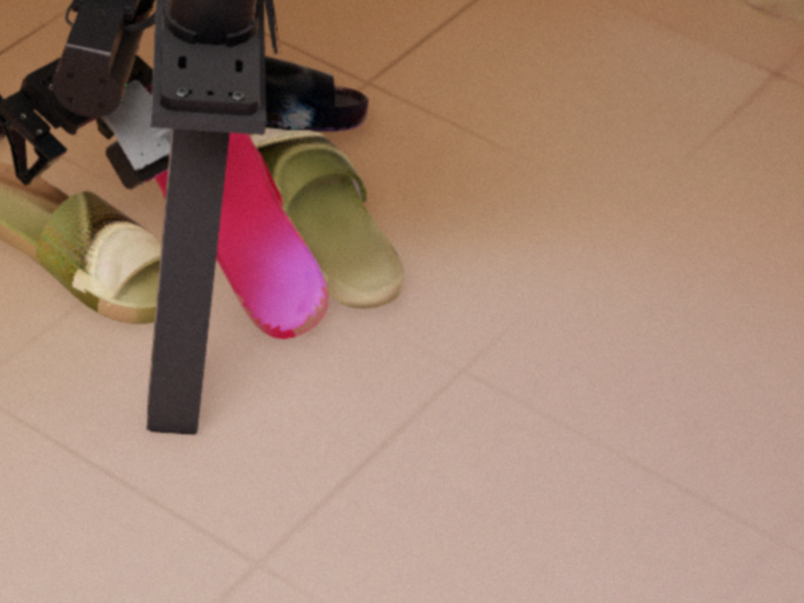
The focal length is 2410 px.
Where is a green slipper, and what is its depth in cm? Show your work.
Location: (97, 236)
Edges: (44, 268), (98, 195)
Span in the image = √((98 − 44)² + (268 − 195)²) = 91 px
Actual span ≈ 8.0 cm
Distance = focal length × actual span / span in the image = 2410 × 8.0 / 91 = 211.9 cm
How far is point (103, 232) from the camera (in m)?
2.106
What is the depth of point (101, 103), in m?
1.915
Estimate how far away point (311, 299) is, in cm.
207.3
